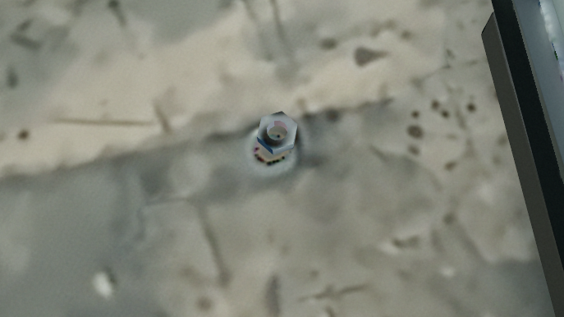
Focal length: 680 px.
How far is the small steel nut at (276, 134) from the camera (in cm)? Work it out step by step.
True size ~ 1.9 cm
Edges: (272, 154), (282, 110)
Size in pixels = sqrt((282 - 272)**2 + (154 - 110)**2) = 45 px
Depth = focal length * true size / size in pixels = 680 * 1.9 / 45 = 28.7 cm
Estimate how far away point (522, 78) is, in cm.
25.4
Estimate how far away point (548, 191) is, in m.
0.243
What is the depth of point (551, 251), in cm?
24.9
